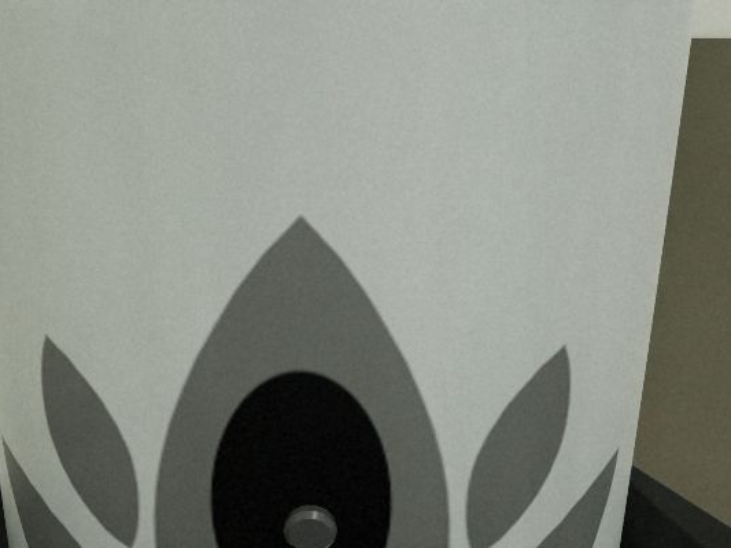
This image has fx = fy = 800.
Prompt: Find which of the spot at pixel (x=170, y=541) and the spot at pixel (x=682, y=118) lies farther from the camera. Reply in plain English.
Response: Ranking the spot at pixel (x=170, y=541) and the spot at pixel (x=682, y=118) by depth, the farther comes out as the spot at pixel (x=682, y=118).

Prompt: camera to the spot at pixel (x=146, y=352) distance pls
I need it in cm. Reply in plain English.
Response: In camera coordinates, the spot at pixel (x=146, y=352) has a depth of 6.3 centimeters.

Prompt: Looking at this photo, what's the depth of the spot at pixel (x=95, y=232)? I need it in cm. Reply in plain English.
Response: The picture puts the spot at pixel (x=95, y=232) at a depth of 6.1 centimeters.

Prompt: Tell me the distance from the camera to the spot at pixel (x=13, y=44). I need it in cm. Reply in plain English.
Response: Looking through the camera, the spot at pixel (x=13, y=44) is about 6.0 centimeters away.

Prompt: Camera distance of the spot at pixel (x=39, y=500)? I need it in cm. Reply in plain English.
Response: The spot at pixel (x=39, y=500) sits 7.3 centimeters from the camera.

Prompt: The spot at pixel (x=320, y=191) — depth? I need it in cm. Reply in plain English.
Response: In camera coordinates, the spot at pixel (x=320, y=191) has a depth of 5.8 centimeters.

